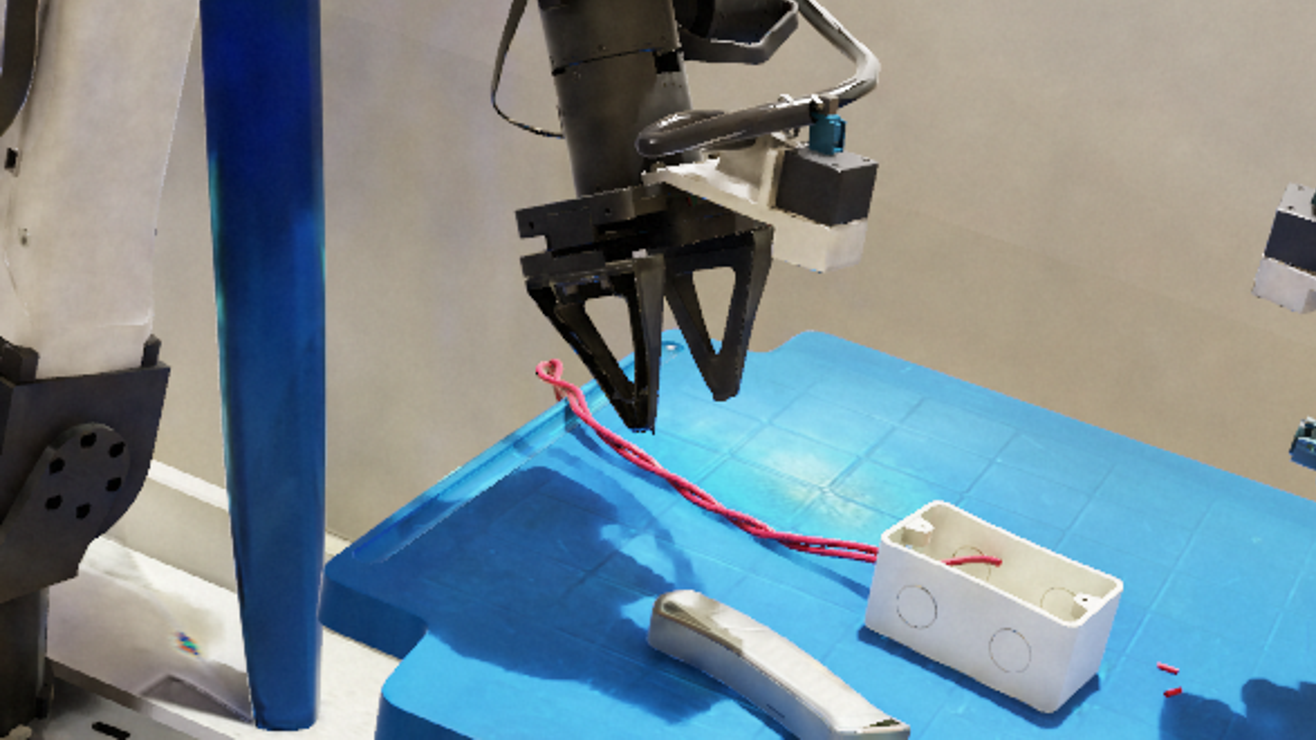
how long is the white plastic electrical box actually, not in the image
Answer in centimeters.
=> About 11.1 cm
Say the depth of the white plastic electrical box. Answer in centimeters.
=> About 91.2 cm
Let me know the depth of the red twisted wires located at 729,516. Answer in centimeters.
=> About 101.1 cm
